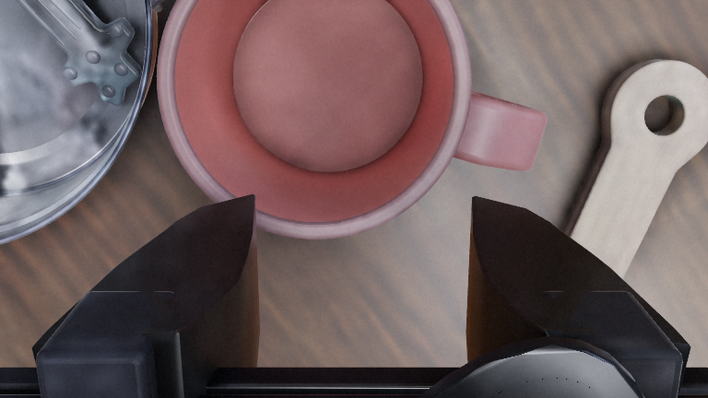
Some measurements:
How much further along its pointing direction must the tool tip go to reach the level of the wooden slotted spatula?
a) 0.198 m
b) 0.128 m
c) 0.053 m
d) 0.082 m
c
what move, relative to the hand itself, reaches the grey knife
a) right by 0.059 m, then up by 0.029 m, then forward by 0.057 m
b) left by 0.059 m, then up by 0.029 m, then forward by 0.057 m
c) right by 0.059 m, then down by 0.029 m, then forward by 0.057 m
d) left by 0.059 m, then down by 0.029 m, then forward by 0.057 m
b
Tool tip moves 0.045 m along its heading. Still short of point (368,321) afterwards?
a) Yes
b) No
a
